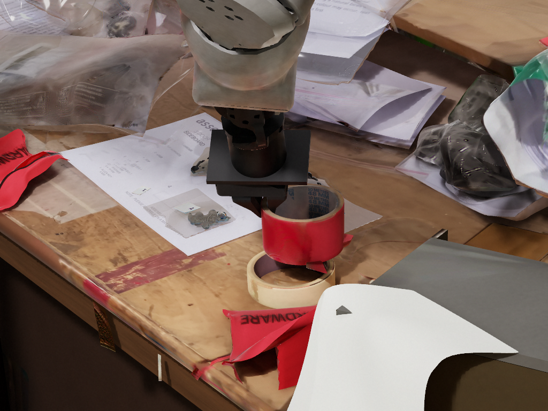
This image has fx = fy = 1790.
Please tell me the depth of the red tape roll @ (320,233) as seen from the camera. 1.86 m.
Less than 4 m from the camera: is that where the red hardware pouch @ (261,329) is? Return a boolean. True
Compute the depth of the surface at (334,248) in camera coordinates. 1.88 m.
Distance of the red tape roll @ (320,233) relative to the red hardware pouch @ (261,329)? 0.12 m.
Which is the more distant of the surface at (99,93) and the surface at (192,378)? The surface at (99,93).
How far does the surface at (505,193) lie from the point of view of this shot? 2.06 m.
